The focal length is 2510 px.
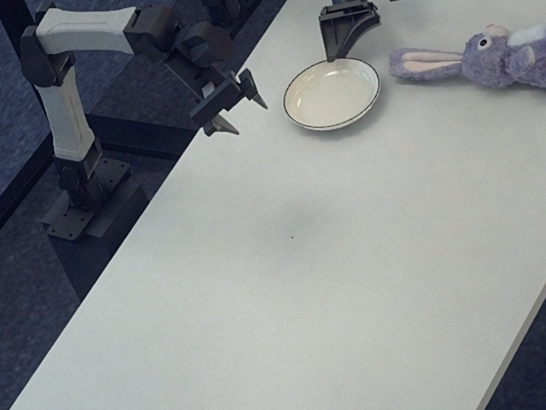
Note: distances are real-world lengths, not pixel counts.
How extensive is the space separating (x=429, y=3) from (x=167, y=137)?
113.1 cm

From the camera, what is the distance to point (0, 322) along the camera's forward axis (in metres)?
5.59

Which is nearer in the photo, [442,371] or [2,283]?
[442,371]

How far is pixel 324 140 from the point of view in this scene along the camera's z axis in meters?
4.56

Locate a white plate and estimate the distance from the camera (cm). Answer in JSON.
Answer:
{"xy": [344, 101], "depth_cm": 460.4}

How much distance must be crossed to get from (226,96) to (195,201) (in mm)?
450

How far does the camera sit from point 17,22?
559.0cm

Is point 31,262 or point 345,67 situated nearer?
point 345,67

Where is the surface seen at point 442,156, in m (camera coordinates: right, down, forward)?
(0.301, -0.085, 4.448)

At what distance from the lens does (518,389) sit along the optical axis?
16.558 ft

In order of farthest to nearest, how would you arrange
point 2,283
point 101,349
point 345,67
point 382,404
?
point 2,283 > point 345,67 > point 101,349 > point 382,404

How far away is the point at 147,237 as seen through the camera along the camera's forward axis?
14.807ft

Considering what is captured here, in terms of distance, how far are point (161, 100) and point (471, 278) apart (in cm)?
187.7

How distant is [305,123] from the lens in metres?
4.58

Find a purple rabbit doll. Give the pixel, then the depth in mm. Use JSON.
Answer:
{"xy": [486, 53], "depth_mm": 4466}

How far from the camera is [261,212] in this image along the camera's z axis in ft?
14.69

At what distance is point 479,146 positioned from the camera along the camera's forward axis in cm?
444.1

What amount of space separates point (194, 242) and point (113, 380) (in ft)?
1.06

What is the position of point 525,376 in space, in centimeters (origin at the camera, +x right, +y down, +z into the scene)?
(50.9, 34.5, 506.6)
